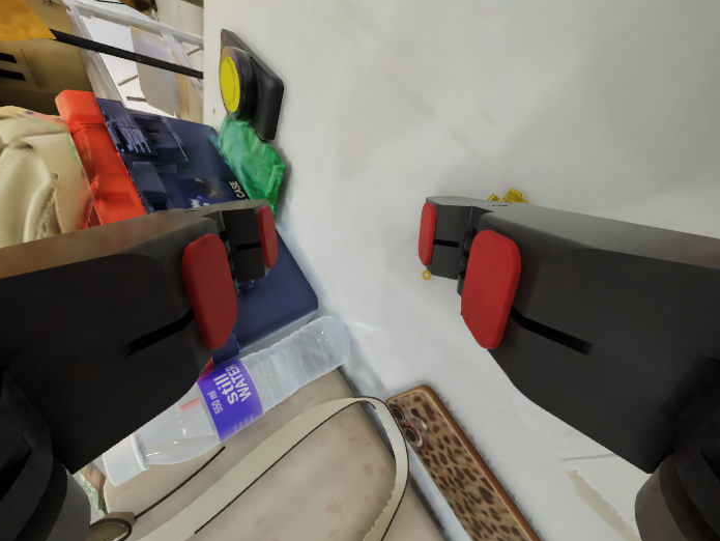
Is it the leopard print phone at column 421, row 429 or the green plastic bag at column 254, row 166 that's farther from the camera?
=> green plastic bag
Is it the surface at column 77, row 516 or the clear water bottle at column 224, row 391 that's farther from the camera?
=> clear water bottle at column 224, row 391
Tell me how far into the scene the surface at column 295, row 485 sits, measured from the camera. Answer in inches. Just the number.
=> 9.0
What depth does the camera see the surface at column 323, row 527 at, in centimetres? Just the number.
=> 22.0
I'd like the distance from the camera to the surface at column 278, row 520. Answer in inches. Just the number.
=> 8.3
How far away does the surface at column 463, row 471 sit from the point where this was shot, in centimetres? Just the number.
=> 21.0
